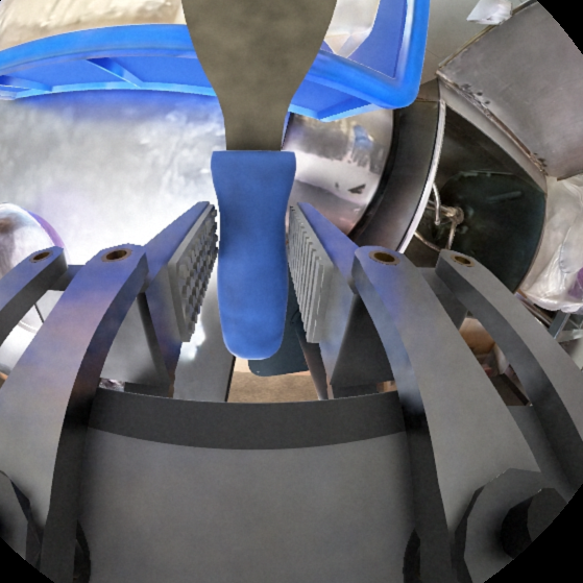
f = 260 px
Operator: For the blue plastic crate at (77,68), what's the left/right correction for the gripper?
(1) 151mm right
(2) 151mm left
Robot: 2
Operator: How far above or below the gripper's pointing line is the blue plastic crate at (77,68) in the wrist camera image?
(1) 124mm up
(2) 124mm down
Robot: 1
